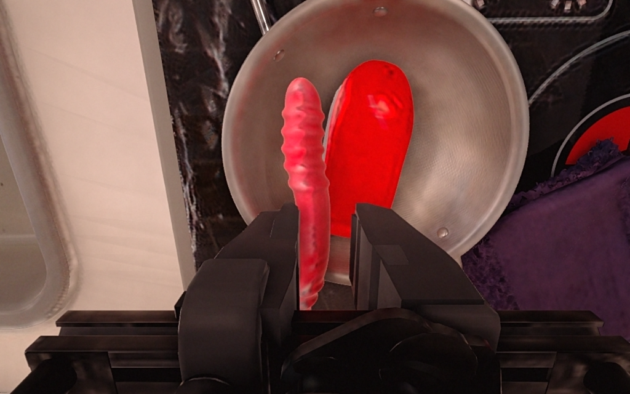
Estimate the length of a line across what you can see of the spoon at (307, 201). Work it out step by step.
Real size ~ 7.3 cm
Opposite edges: (298, 77), (315, 302)
Apparent size = sqrt((315 - 298)**2 + (302 - 77)**2) = 226 px
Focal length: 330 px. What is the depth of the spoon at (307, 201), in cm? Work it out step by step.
Depth = focal length * real size / apparent size = 330 * 7.3 / 226 = 10.7 cm
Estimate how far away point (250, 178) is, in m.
0.119
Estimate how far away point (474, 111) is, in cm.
12.0
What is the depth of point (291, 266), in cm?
6.3
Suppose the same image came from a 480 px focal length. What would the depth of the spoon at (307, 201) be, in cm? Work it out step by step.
Depth = focal length * real size / apparent size = 480 * 7.3 / 226 = 15.5 cm
